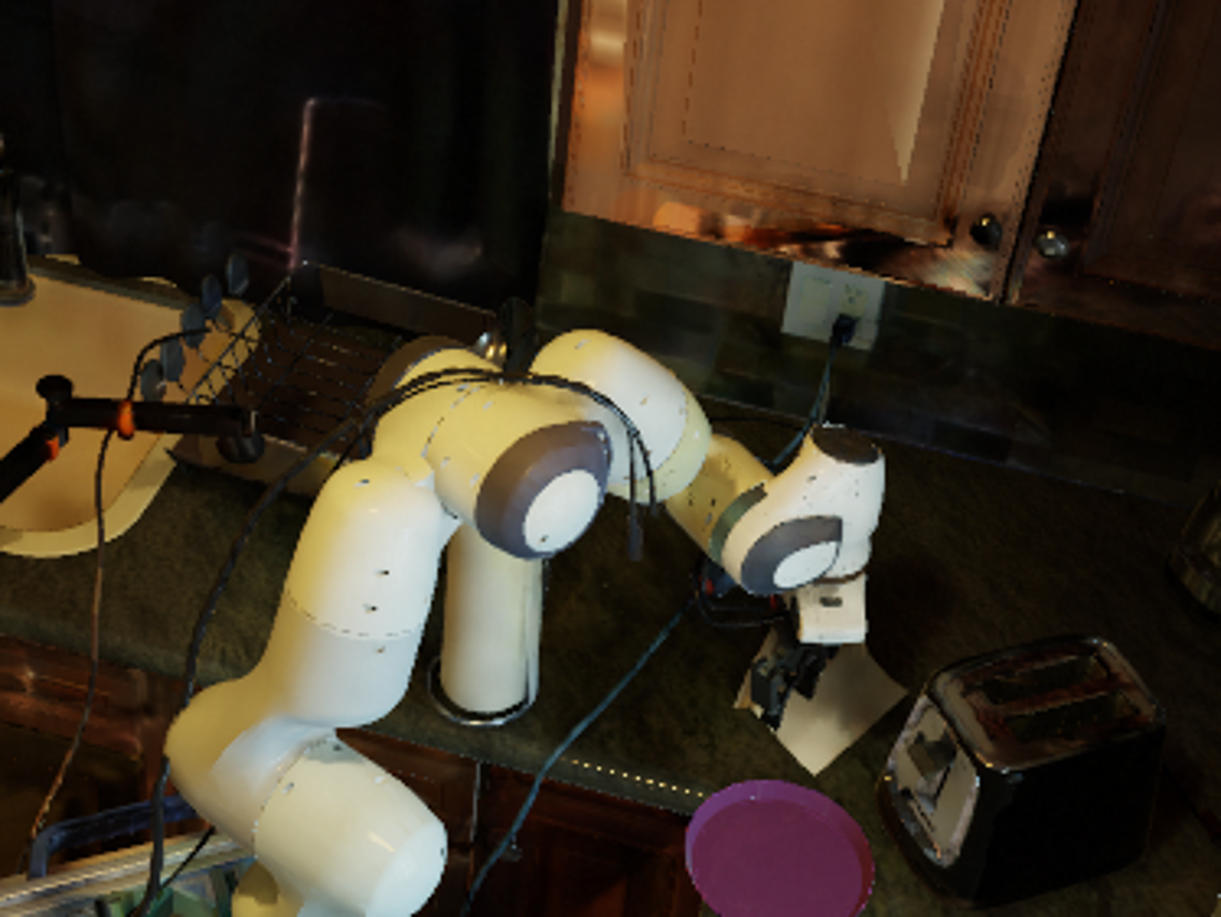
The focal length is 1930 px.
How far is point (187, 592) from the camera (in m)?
2.103
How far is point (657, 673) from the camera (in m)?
2.076
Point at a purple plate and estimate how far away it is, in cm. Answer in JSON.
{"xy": [739, 863], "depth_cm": 187.9}
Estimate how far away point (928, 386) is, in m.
2.393
